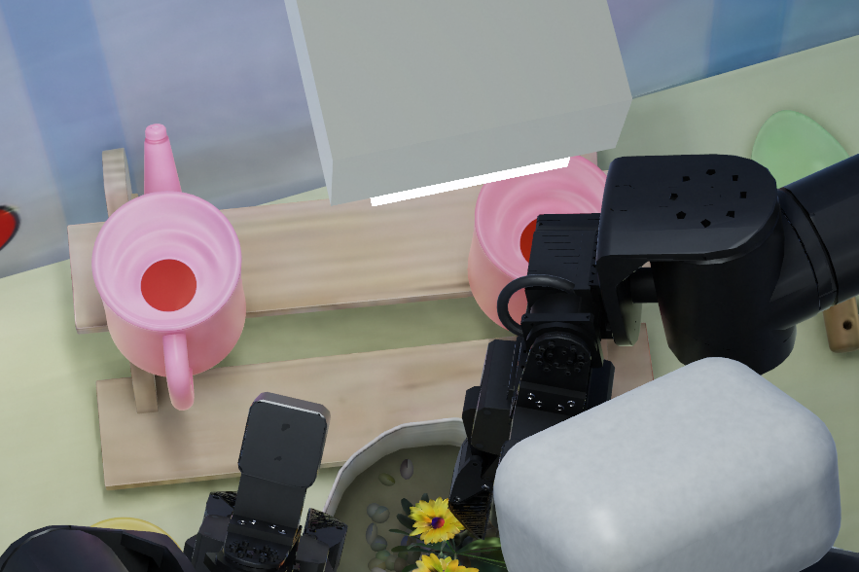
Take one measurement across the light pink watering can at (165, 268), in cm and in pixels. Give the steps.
Actual span ≈ 10.1 cm
Endpoints: (105, 310), (231, 224)
Span in pixels = √((231 - 105)² + (310 - 224)²) = 153 px
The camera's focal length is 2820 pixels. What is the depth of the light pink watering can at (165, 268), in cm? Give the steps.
Distance from the camera = focal length × actual span / span in pixels = 2820 × 10.1 / 153 = 186.2 cm
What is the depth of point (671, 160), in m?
1.601
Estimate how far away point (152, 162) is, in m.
1.904
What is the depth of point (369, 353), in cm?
205.2
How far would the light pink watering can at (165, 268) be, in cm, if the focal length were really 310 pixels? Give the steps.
Distance from the camera = focal length × actual span / span in pixels = 310 × 10.1 / 153 = 20.5 cm
